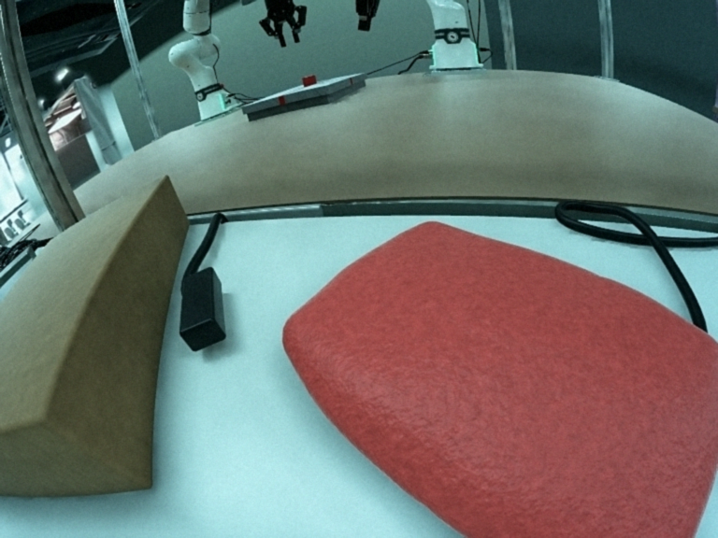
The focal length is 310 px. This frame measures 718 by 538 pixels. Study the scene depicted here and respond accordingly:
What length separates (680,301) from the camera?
7.9cm

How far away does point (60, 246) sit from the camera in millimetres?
140

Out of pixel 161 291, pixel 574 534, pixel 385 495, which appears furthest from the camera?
pixel 161 291

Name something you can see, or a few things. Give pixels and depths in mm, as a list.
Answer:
- carton (89, 354): 66 mm
- lid (324, 89): 568 mm

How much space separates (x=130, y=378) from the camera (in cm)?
8.3

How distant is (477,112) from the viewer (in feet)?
1.09

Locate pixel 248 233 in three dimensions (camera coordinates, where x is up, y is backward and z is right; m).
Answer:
(0.022, -0.184, -0.069)

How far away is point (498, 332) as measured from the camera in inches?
2.49

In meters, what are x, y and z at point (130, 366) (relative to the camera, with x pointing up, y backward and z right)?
(-0.034, -0.086, -0.081)

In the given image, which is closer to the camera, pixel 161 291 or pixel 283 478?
pixel 283 478

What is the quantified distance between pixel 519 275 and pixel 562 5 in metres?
2.44

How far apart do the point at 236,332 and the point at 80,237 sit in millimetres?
129

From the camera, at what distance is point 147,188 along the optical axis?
176 mm

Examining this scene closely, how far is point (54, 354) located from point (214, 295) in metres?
0.07

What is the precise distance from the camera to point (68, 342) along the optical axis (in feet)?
0.19

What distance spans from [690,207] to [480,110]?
28.3 cm

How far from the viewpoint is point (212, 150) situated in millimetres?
457

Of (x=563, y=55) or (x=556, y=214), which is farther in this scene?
(x=563, y=55)
